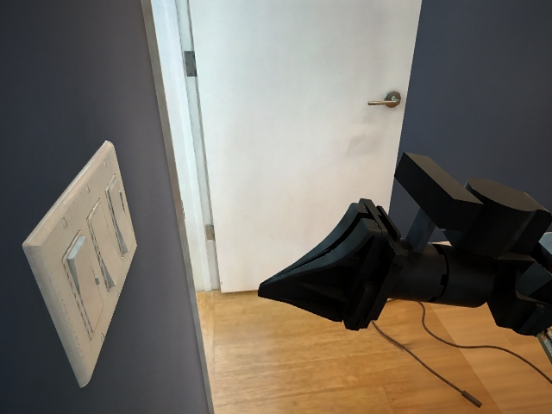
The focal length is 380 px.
Prompt: Compute the depth of the spot at pixel <290, 3> in camera coordinates.
Options: 1.29 m | 0.71 m
Response: 1.29 m

Prompt: Camera-to-switch paddle located at <123, 233> range?
Options: 0.52 m | 0.21 m | 0.80 m | 0.33 m
Response: 0.33 m

Prompt: Are the camera and the wall light switch located at <45, 244> separated by more than 0.15 m?
Options: Yes | No
Response: Yes

Prompt: Please report the distance between the lens and the spot at pixel <537, 221>.
Options: 0.32 m | 0.53 m
Response: 0.32 m

Prompt: How far would I have to move to get from the switch paddle located at <123, 233> to the wall light switch located at <45, 244> in a straight line?
Options: 0.13 m | 0.04 m | 0.07 m
Response: 0.13 m

